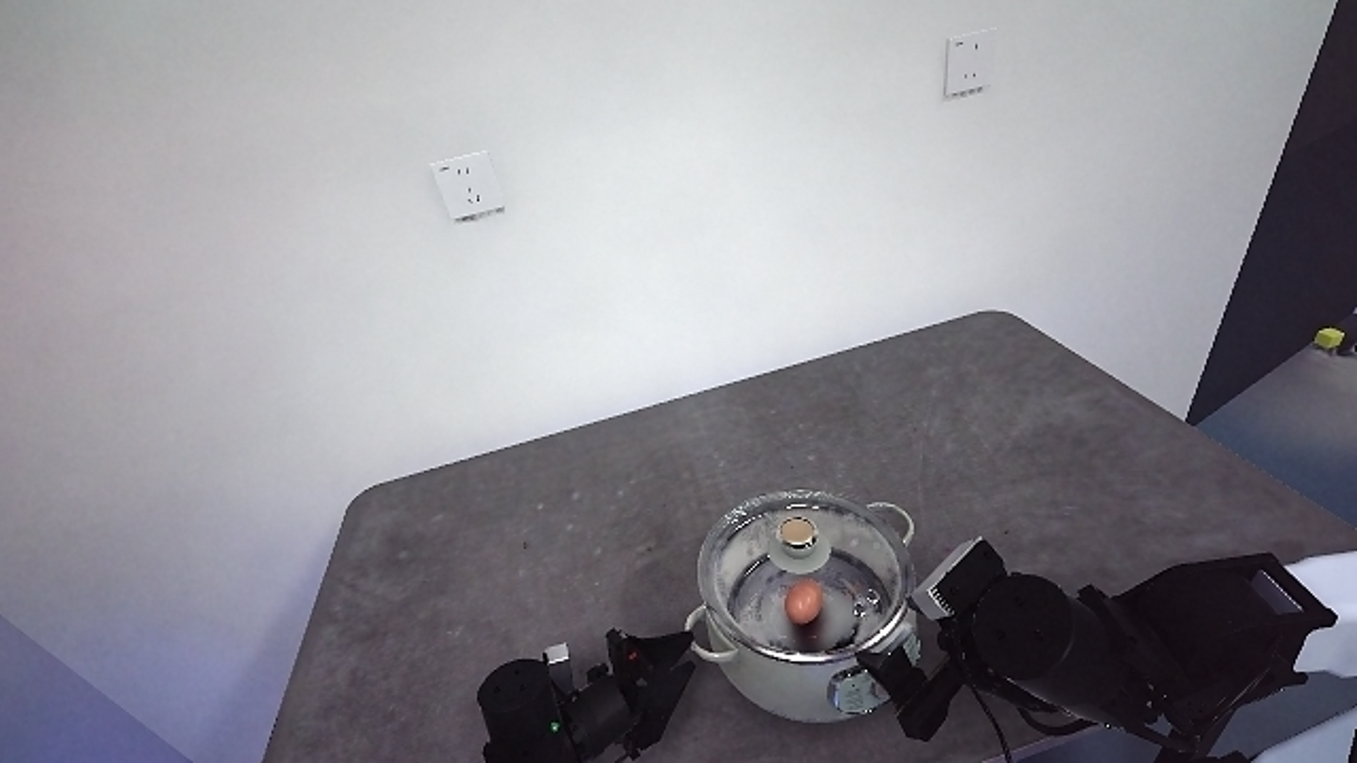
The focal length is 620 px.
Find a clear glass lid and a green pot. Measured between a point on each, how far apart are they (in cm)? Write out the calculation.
Clear glass lid: pixel (794, 588), depth: about 65.3 cm
Green pot: pixel (817, 681), depth: about 62.4 cm
Offset in the image plane: about 8.6 cm
Depth offset = 65.3 - 62.4 = 2.9 cm
Straight-line distance = sqrt(offset in the image plane^2 + depth offset^2) = sqrt(8.6^2 + 2.9^2) = 9.1 cm
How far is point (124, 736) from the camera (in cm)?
132.6
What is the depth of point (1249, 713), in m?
1.279
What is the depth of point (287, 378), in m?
1.047
